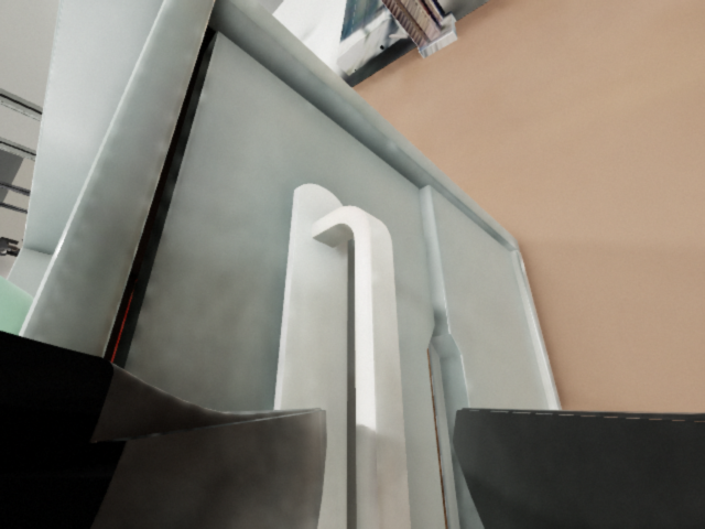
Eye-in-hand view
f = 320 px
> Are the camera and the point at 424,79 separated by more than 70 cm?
No.
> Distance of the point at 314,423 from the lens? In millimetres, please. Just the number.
60
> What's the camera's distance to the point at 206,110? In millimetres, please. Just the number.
114
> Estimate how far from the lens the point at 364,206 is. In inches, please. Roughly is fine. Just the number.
7
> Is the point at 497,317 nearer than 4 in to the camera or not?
No.
